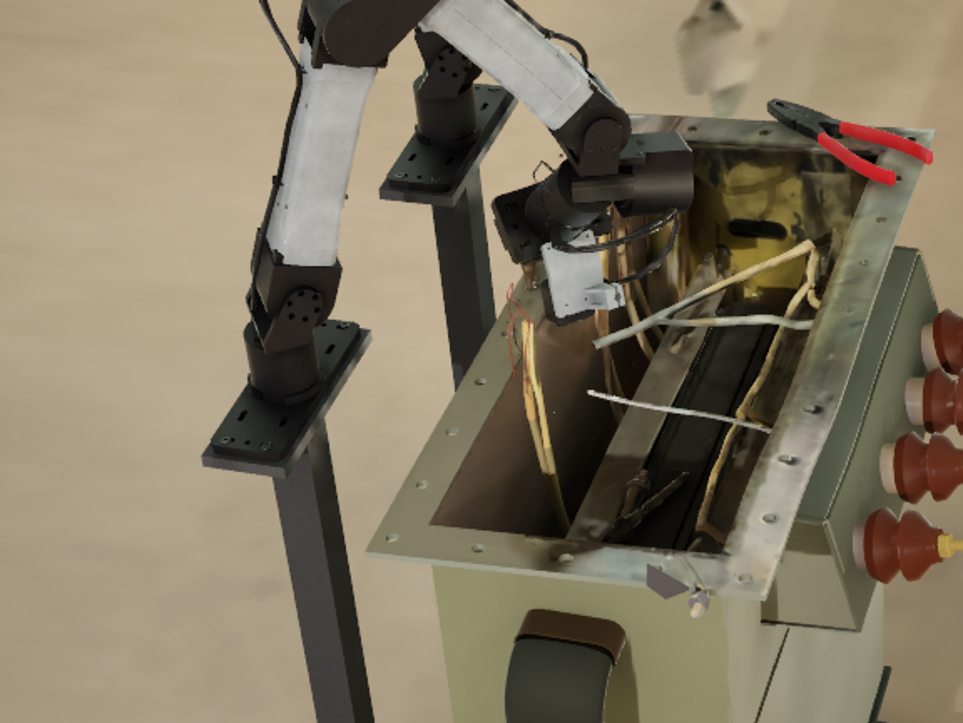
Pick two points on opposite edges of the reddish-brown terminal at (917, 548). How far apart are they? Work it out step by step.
Real span ≈ 6.1 cm
Edge pixels: (917, 510), (917, 580)
Span in pixels = 580 − 510 = 70 px
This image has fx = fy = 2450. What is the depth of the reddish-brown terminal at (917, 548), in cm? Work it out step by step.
Depth = focal length × real span / span in pixels = 2450 × 6.1 / 70 = 213.5 cm
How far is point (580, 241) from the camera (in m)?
2.257
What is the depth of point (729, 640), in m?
2.066
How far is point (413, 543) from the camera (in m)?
2.083
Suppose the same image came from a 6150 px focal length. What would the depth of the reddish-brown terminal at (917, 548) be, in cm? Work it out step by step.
Depth = focal length × real span / span in pixels = 6150 × 6.1 / 70 = 535.9 cm
